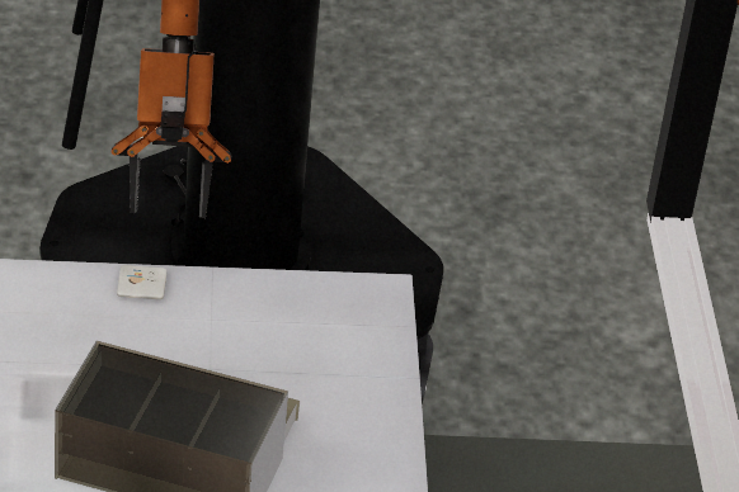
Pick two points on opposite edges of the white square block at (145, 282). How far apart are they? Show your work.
Actual size ≈ 5.7 cm
Edges: (118, 280), (165, 284)
Size in the image = √((165 − 118)² + (284 − 280)²) = 47 px
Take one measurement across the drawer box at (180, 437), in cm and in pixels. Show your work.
Actual size ≈ 25.7 cm
Edges: (58, 404), (279, 464)
Size in the image = √((279 − 58)² + (464 − 404)²) = 229 px
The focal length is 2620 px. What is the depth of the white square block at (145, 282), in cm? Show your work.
Depth = focal length × actual size / size in the image = 2620 × 5.7 / 47 = 317.7 cm
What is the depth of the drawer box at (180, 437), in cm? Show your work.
Depth = focal length × actual size / size in the image = 2620 × 25.7 / 229 = 294.0 cm
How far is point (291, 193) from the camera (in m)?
3.425
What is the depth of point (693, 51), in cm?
404.8
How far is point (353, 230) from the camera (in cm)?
361.4
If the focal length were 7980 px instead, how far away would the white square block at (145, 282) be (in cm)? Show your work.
Depth = focal length × actual size / size in the image = 7980 × 5.7 / 47 = 967.8 cm
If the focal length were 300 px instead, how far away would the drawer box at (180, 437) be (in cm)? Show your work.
Depth = focal length × actual size / size in the image = 300 × 25.7 / 229 = 33.7 cm
